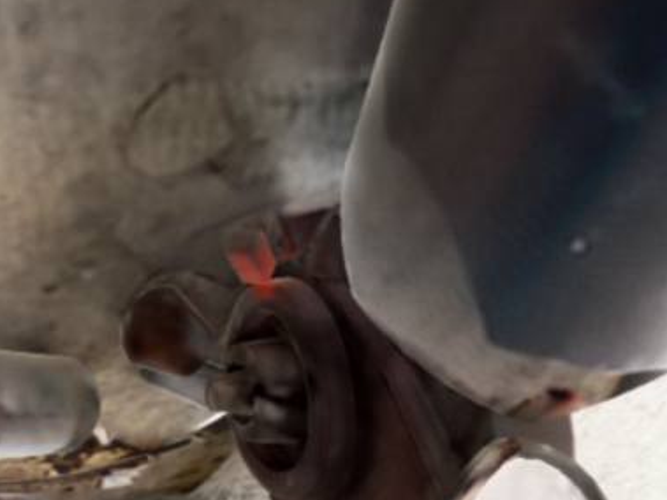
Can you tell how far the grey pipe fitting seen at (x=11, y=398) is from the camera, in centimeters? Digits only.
19.7
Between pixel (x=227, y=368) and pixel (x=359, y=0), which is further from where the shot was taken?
pixel (x=227, y=368)
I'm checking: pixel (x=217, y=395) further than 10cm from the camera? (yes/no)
Yes.
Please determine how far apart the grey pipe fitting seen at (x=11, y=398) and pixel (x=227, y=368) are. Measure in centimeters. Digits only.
5.8
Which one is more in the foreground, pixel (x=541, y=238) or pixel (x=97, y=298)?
pixel (x=541, y=238)
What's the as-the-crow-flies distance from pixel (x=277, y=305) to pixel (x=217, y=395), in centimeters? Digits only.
2.6
